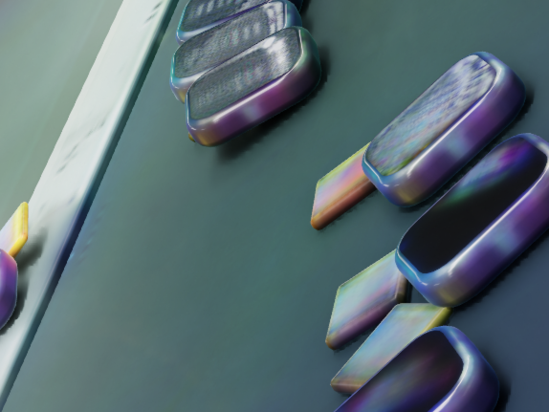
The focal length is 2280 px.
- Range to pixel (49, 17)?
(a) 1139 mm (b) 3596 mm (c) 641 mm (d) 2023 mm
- a
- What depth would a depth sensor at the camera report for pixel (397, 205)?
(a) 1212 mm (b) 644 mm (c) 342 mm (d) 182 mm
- b
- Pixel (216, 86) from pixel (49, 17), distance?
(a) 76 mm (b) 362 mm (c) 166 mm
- b
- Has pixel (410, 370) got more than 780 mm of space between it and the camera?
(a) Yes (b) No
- b
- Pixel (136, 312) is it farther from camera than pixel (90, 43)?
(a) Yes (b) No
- b
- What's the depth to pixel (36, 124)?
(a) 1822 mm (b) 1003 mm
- b
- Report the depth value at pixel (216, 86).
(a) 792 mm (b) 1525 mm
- a
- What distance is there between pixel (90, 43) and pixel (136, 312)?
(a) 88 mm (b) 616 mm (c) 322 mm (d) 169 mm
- c
